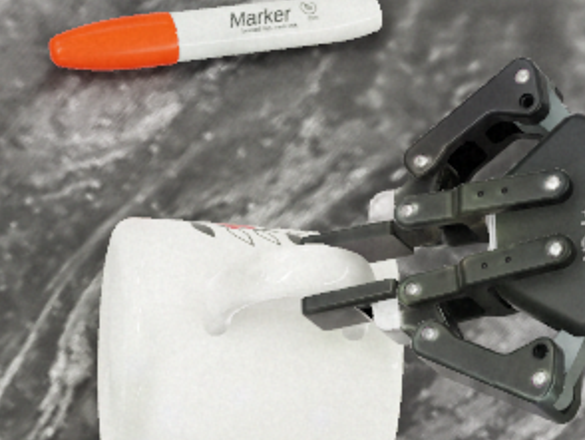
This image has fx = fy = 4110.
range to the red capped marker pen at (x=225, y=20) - 1.65 metres
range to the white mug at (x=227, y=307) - 1.49 metres
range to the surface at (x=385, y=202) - 1.48 metres
